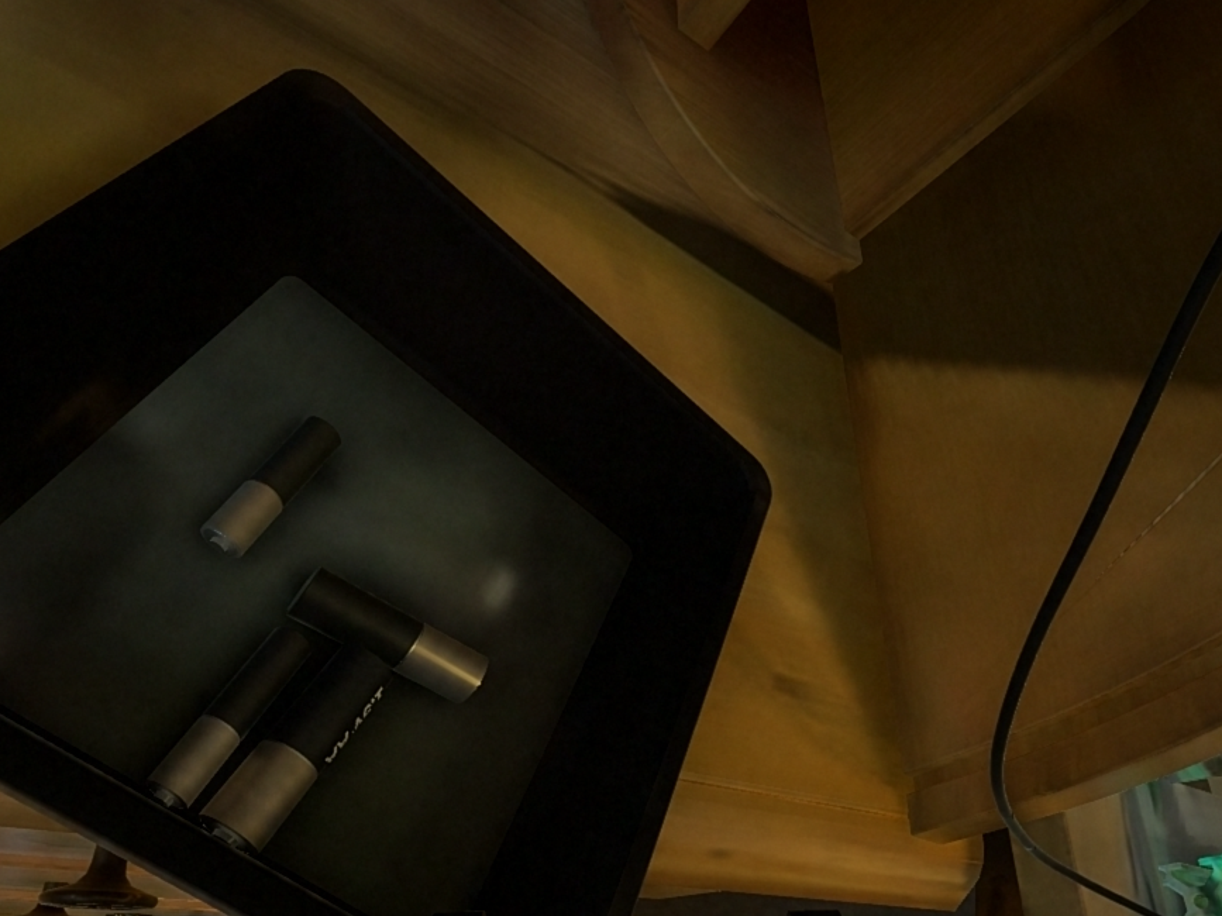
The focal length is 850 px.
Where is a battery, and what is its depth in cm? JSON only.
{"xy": [298, 758], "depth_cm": 18.1}
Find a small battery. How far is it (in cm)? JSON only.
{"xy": [295, 471], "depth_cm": 21.0}
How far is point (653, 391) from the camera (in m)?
0.244
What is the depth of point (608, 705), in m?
0.230
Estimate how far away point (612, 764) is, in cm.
20.8
